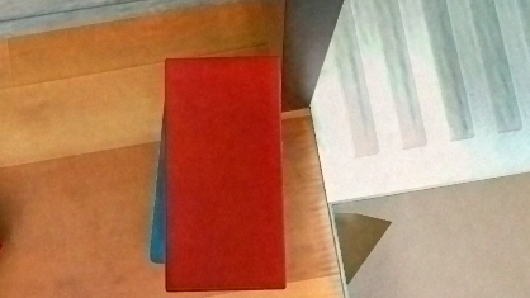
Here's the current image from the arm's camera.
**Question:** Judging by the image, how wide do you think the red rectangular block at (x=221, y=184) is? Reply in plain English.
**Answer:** Around 3.0cm, I'd say.

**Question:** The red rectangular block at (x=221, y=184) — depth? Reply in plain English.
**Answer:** The red rectangular block at (x=221, y=184) sits about 12.2cm away.

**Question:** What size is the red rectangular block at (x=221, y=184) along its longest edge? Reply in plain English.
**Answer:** 5.9cm.

